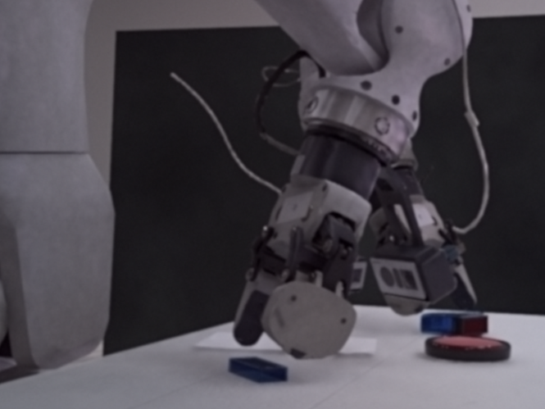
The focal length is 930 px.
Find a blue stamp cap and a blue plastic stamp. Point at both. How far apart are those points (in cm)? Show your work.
Blue stamp cap: pixel (274, 374), depth ~ 60.6 cm
Blue plastic stamp: pixel (474, 324), depth ~ 89.3 cm
Gap in the image plane ~ 16.9 cm
Depth gap = 89.3 - 60.6 = 28.7 cm
Distance = sqrt(gap in the image plane**2 + depth gap**2) = sqrt(16.9**2 + 28.7**2) = 33.3 cm
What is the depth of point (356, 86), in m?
0.631
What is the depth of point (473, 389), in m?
0.607
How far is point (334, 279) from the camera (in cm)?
59.9
